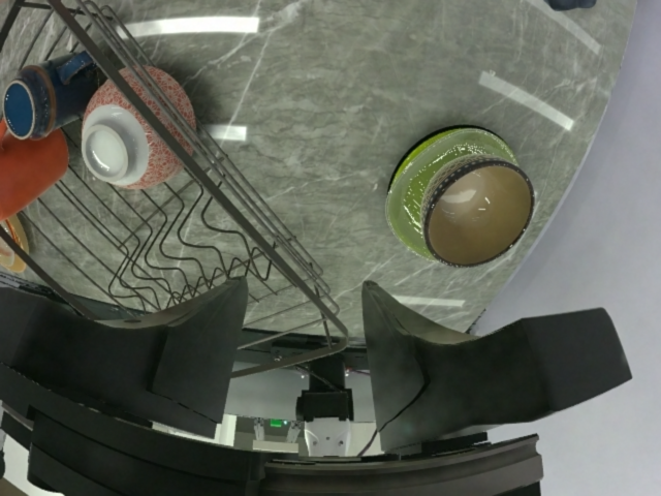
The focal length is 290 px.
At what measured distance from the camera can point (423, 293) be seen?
406 mm

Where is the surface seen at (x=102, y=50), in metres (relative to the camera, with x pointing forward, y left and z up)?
(0.169, 0.218, 0.190)

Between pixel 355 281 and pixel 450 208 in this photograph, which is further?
pixel 355 281

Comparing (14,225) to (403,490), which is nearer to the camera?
(403,490)

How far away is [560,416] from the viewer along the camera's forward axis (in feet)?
0.897

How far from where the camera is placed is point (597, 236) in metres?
0.274

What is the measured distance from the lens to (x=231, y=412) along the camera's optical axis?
773mm

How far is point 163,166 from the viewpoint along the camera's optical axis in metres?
0.201

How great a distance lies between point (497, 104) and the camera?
22.8cm

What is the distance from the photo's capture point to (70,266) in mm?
350

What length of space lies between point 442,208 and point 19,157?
41.6 centimetres

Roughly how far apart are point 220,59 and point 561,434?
60.6cm

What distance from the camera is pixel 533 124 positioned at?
0.778 feet

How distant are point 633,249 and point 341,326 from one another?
1.201 ft

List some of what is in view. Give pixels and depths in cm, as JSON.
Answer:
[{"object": "dark blue mug", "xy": [62, 89], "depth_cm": 13.0}, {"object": "black wire dish rack", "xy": [213, 189], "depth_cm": 15.7}, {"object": "plate", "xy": [448, 127], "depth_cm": 22.9}]

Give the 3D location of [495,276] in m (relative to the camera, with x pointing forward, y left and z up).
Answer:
(0.390, -0.250, -0.043)

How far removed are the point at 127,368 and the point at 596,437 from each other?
0.468 metres

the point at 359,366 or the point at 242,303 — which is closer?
the point at 242,303
